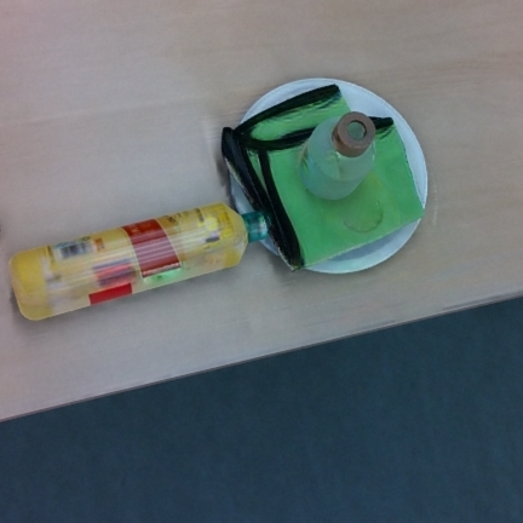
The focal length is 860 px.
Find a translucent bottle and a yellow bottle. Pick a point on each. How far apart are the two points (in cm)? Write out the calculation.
Translucent bottle: pixel (343, 177), depth ≈ 78.5 cm
Yellow bottle: pixel (174, 240), depth ≈ 75.3 cm
Gap in the image plane ≈ 16.0 cm
Depth gap = 78.5 - 75.3 = 3.2 cm
Straight-line distance = √(gap in the image plane² + depth gap²) = √(16.0² + 3.2²) = 16.3 cm
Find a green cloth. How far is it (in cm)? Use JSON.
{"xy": [253, 165], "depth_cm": 82.9}
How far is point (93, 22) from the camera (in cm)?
85.1
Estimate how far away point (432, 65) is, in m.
0.928
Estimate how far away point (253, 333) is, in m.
0.812
